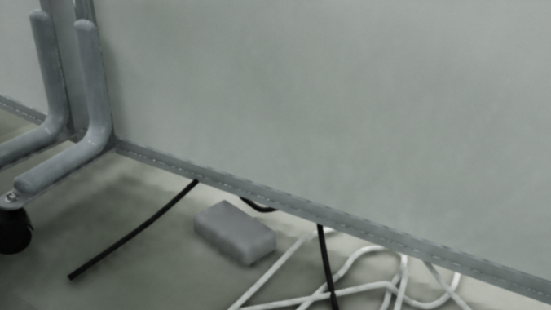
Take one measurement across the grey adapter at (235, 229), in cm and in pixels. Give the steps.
True span ≈ 6.4 cm
Opposite edges: (221, 250), (247, 213)
Apparent span = √((247 − 221)² + (250 − 213)²) = 45 px
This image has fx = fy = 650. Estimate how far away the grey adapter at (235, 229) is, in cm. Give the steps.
Distance from the camera = focal length × true span / apparent span = 650 × 6.4 / 45 = 92.4 cm
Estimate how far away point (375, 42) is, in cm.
66.7
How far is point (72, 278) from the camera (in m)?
0.798
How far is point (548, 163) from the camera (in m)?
0.636
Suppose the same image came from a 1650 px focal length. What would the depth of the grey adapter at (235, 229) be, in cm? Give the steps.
Distance from the camera = focal length × true span / apparent span = 1650 × 6.4 / 45 = 234.7 cm
